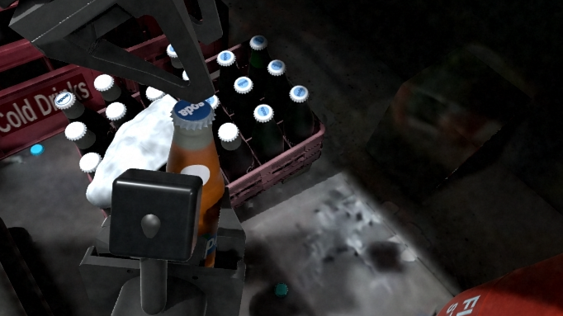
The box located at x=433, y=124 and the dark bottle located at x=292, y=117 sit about 25.6 cm from each other.
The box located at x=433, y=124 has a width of 16.9 cm.
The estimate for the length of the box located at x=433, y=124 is 29.0 cm.
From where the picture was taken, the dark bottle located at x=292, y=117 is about 60.1 cm away.
